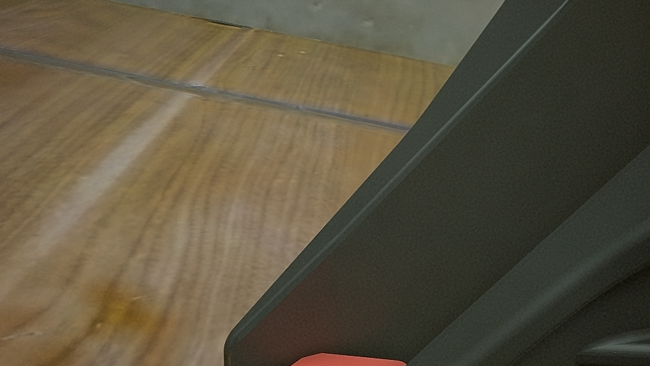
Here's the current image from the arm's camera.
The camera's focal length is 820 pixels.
How much distance separates the camera from the spot at column 519, row 104? Answer in centimeters.
=> approximately 10.5 centimeters
How far from the camera would you say the spot at column 49, row 203 is? Answer in centimeters.
=> approximately 34.8 centimeters
Camera distance of the spot at column 300, row 13? Answer in centimeters.
=> approximately 74.5 centimeters
Relative to the camera, is the spot at column 647, row 55 nearer than the spot at column 218, row 313? Answer yes or no.
=> yes
How far do you reckon the spot at column 647, row 55 is from the spot at column 519, row 104? Answer in centimeters.
=> approximately 2.1 centimeters
Compute the depth of the spot at column 389, row 111 in camera coordinates. Answer in centimeters.
=> approximately 56.9 centimeters
what is distance of the spot at column 388, row 245 to the camera
Answer in centimeters.
=> approximately 10.5 centimeters
